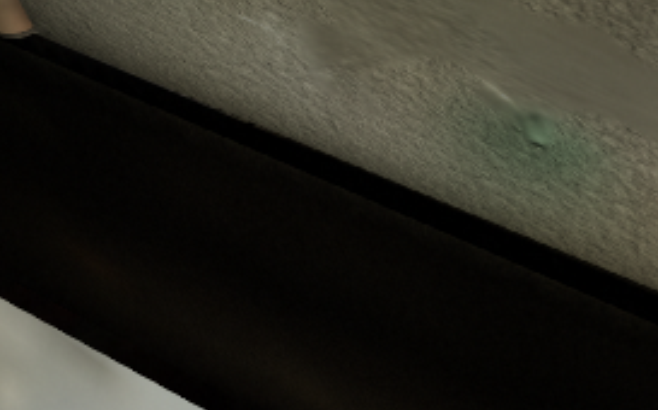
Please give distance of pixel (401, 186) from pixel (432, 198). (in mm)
The distance separating pixel (401, 186) and pixel (432, 198) is roughly 19 mm.
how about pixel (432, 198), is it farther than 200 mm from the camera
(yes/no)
yes
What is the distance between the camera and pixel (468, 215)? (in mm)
The depth of pixel (468, 215) is 554 mm.
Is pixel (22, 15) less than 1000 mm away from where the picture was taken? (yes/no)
yes
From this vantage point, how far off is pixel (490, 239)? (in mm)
The z-distance from the camera to pixel (490, 239) is 564 mm.
